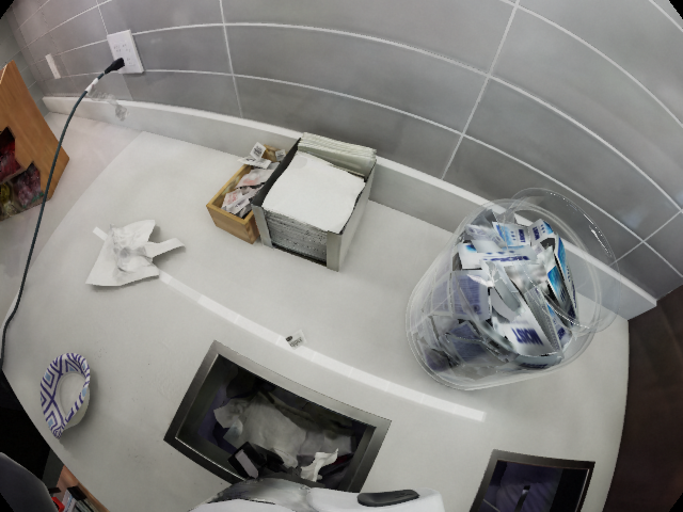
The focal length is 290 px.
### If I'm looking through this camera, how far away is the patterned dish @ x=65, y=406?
about 0.290 metres

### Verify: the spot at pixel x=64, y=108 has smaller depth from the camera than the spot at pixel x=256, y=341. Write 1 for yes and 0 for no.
0

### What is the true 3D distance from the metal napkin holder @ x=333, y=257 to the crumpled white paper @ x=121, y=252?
about 0.394 metres

